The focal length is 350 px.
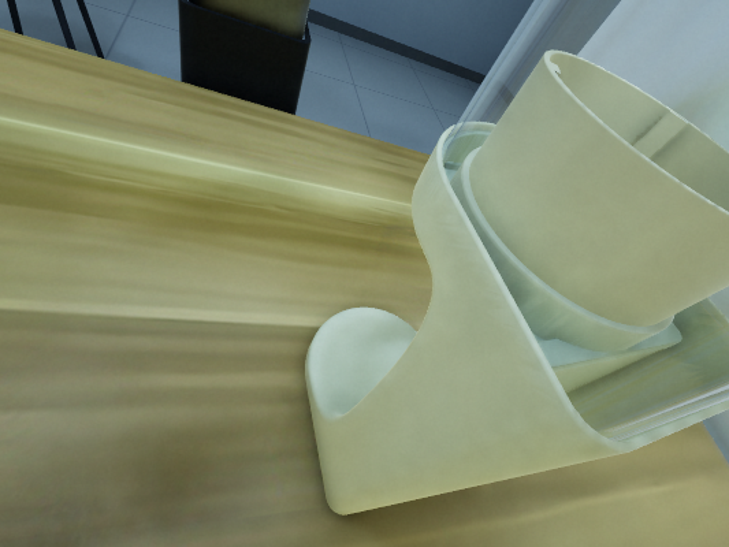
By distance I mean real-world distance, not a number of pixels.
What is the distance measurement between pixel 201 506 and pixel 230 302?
126 mm

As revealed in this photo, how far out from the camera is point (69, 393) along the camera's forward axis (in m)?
0.202

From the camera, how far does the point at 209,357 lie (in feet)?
0.780

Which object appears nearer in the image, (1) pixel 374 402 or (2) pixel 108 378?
(1) pixel 374 402

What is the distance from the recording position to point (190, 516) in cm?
18.7

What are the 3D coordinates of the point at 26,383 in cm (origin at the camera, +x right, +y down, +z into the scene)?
(-17.9, 5.9, 19.9)

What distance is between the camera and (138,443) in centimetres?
19.9

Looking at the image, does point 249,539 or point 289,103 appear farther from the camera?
point 289,103

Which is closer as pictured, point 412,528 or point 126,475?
point 126,475

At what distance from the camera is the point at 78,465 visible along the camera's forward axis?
186mm

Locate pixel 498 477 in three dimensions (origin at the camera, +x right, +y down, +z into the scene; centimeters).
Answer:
(3.7, 5.7, 9.7)

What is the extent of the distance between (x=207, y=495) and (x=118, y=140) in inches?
11.79

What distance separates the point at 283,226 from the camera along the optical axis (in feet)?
1.079

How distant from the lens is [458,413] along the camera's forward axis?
102mm

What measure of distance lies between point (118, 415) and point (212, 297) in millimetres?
90

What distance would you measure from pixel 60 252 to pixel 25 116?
5.80 inches

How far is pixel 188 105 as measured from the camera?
385 millimetres
